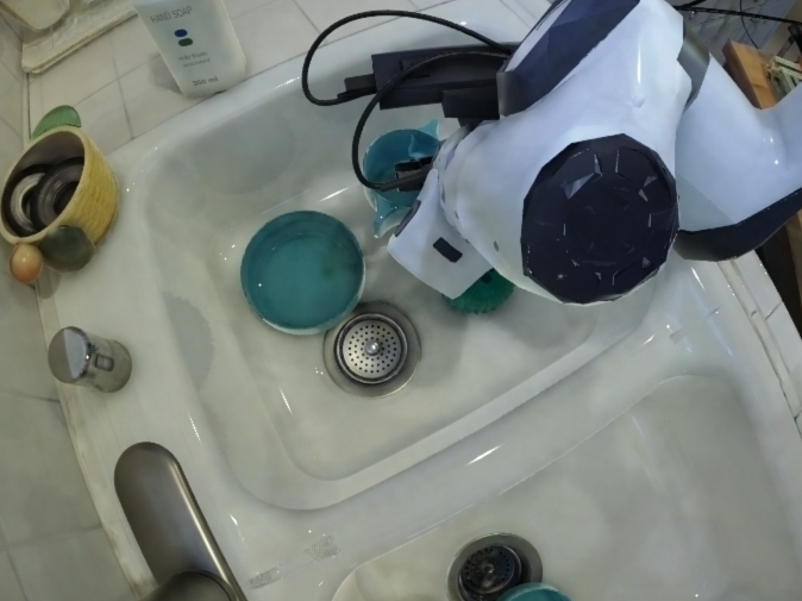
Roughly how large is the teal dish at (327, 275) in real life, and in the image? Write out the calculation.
Physical span ~ 15.0 cm
Opposite edges: (240, 272), (365, 272)
Apparent span = 365 - 240 = 125 px
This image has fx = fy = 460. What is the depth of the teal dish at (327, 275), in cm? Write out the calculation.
Depth = focal length * physical span / apparent span = 460 * 15.0 / 125 = 55.2 cm
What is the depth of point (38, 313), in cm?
35.8
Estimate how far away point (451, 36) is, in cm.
45.0
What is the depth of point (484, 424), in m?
0.359
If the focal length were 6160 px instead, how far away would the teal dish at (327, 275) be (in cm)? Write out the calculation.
Depth = focal length * physical span / apparent span = 6160 * 15.0 / 125 = 739.2 cm
